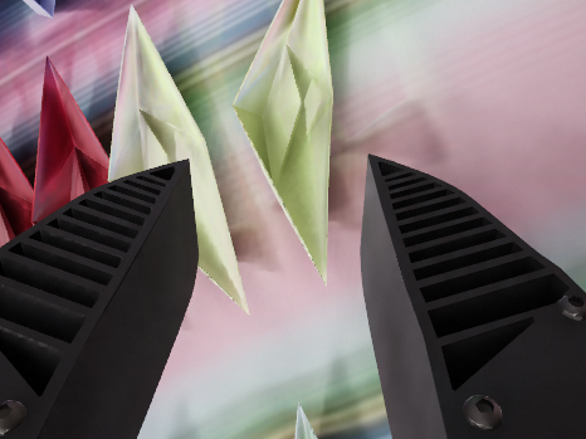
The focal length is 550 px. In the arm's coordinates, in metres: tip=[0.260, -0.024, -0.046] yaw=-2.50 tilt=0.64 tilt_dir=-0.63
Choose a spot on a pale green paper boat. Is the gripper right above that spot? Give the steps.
Pale green paper boat: at (273, 91)
Spot straight below the gripper: (317, 215)
Gap right in the image ≈ -0.015 m
Gap up in the image ≈ 0.036 m
Image right, in the arm's axes = (cos(yaw), sin(yaw)) = (cos(-2.50), sin(-2.50)) = (-0.801, -0.598)
Image up, in the arm's axes = (-sin(yaw), cos(yaw)) = (0.598, -0.801)
Move = gap right × image right + gap up × image up = -0.015 × (-0.801, -0.598) + 0.036 × (0.598, -0.801) = (0.034, -0.020) m
New position = tip + move = (0.260, -0.024) + (0.034, -0.020) = (0.294, -0.044) m
Length of the move = √(0.034² + (-0.020)²) = 0.039 m
Lined up (within 0.02 m)? 0.039 ≥ 0.02, so no
